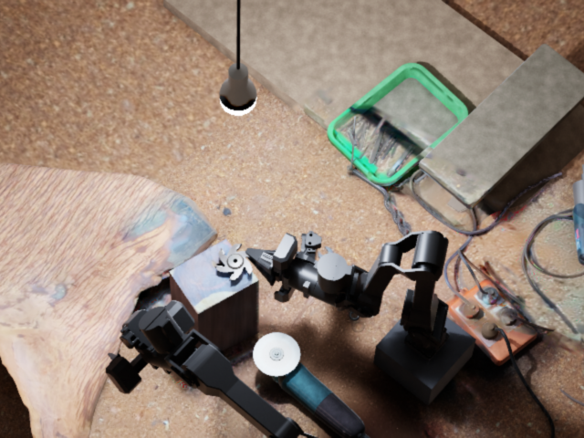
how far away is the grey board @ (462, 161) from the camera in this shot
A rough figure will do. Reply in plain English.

The grey board @ (462, 161) sits 4.5 metres from the camera.

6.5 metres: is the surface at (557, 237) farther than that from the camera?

no

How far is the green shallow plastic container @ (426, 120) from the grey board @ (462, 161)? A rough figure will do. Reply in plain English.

The grey board @ (462, 161) lies at a distance from the green shallow plastic container @ (426, 120) of about 0.2 metres.

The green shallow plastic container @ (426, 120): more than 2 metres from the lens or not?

yes

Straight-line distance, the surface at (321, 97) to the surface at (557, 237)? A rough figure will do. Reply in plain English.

The surface at (321, 97) and the surface at (557, 237) sit about 0.6 metres from each other.

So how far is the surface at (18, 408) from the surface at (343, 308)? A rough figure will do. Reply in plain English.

Between the surface at (18, 408) and the surface at (343, 308), the distance is 0.7 metres.

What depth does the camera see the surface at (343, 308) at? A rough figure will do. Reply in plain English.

From where the picture was taken, the surface at (343, 308) is about 4.3 metres away.

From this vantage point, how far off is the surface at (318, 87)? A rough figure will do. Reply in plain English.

From the lens, the surface at (318, 87) is about 4.7 metres away.

